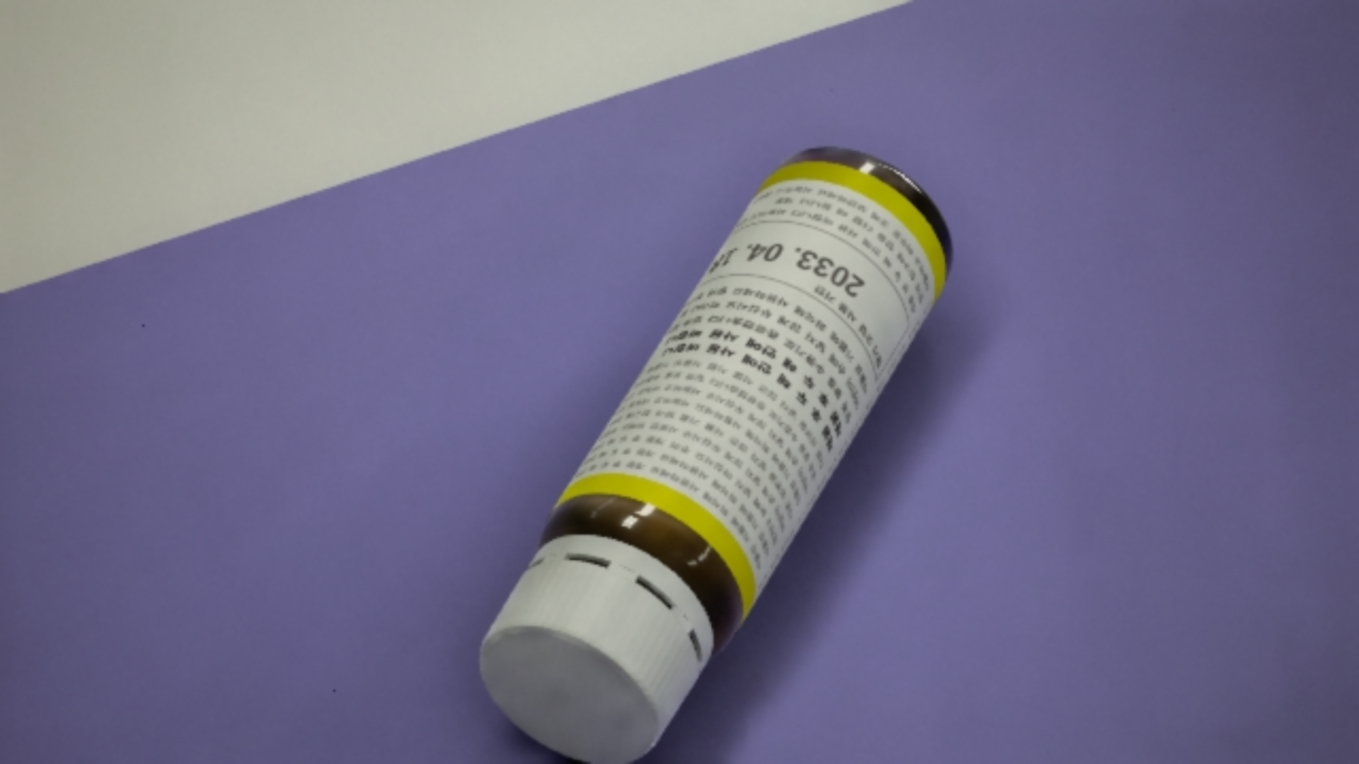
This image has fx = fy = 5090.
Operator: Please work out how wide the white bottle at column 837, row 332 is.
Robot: approximately 0.024 m
